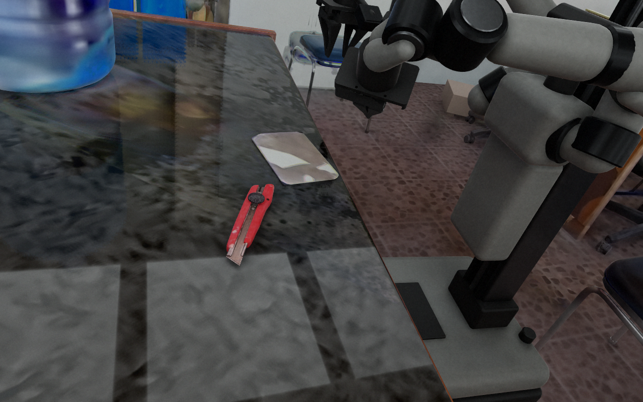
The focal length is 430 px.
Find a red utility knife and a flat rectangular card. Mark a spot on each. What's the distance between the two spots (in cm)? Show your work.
Red utility knife: pixel (246, 222), depth ≈ 54.8 cm
Flat rectangular card: pixel (281, 147), depth ≈ 72.8 cm
Difference across the image ≈ 12.0 cm
Depth difference = 72.8 − 54.8 = 18.0 cm
Total distance = √(difference across the image² + depth difference²) = √(12.0² + 18.0²) = 21.6 cm
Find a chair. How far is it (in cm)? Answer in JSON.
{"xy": [630, 285], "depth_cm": 112.7}
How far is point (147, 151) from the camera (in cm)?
64.5
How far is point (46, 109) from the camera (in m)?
0.68
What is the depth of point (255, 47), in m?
1.11
